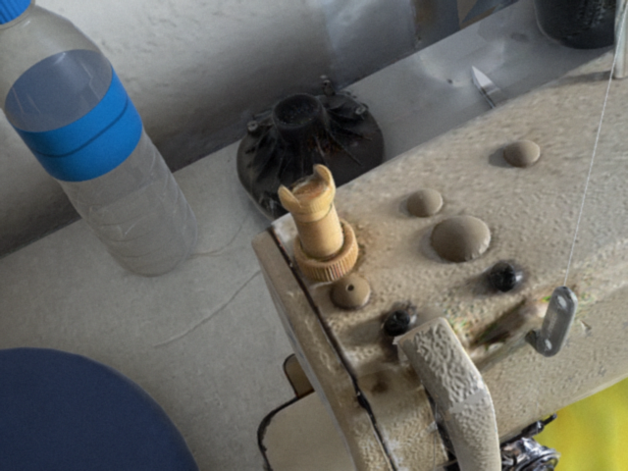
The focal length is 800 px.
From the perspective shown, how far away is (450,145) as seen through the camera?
269 millimetres

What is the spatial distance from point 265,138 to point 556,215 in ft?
1.098

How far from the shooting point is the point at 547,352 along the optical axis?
8.95 inches

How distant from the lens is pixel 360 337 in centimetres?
23.2

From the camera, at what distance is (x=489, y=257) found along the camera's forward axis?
238mm

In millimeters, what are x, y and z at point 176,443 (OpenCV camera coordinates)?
(-68, 103, 395)

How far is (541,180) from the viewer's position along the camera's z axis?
0.825 feet

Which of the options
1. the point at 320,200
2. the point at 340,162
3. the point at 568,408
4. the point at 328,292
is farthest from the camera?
the point at 340,162

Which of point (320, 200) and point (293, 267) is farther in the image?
point (293, 267)

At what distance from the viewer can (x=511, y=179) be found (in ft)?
0.835

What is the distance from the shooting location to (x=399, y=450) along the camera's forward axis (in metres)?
0.251

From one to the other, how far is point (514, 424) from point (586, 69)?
12.5 centimetres

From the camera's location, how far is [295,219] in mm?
228

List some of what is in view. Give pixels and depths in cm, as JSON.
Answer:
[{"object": "black handled scissors", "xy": [495, 97], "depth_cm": 57.4}, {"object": "clear water bottle", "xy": [51, 96], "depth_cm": 41.6}]

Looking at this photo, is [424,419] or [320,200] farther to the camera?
[424,419]

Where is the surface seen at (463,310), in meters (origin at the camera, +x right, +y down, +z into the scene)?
(0.043, 0.022, 0.230)

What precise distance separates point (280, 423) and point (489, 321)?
264 mm

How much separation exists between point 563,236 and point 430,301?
4.5 cm
